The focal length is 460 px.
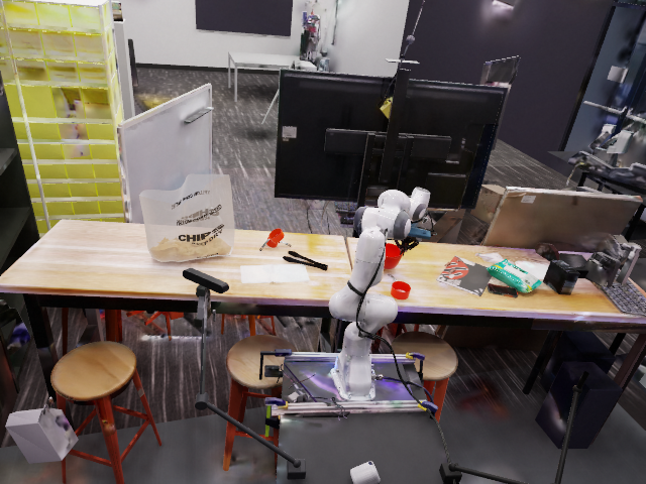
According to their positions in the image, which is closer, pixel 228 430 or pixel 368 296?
pixel 368 296

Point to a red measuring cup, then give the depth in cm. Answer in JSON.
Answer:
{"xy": [402, 292], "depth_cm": 208.8}

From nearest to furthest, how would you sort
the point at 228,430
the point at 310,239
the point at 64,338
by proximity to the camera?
the point at 228,430, the point at 310,239, the point at 64,338

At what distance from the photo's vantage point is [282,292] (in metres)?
2.061

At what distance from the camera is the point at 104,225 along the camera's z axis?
94.54 inches

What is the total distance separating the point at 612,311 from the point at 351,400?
4.518ft

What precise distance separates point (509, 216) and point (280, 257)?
1.267m

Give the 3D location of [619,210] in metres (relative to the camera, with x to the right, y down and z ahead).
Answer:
(1.607, -0.172, 2.518)

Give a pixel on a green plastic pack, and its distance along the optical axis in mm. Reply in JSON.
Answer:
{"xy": [514, 275], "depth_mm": 2300}

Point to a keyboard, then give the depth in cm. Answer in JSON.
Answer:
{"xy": [633, 305], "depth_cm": 224.3}

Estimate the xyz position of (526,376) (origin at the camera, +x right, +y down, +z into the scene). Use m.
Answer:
(1.370, 0.908, 3.127)

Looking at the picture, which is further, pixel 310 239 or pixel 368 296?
pixel 310 239

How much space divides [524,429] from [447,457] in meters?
1.413

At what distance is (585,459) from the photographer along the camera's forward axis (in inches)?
102.72

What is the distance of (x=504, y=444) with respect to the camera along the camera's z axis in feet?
8.660

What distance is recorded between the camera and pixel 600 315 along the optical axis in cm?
218.1

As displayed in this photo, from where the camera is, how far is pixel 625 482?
250.8 centimetres

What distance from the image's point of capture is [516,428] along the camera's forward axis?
9.012 feet

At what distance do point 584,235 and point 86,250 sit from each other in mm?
2639

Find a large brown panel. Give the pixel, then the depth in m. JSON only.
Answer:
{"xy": [518, 213], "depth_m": 2.517}

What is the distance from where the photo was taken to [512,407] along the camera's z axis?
287.8 centimetres
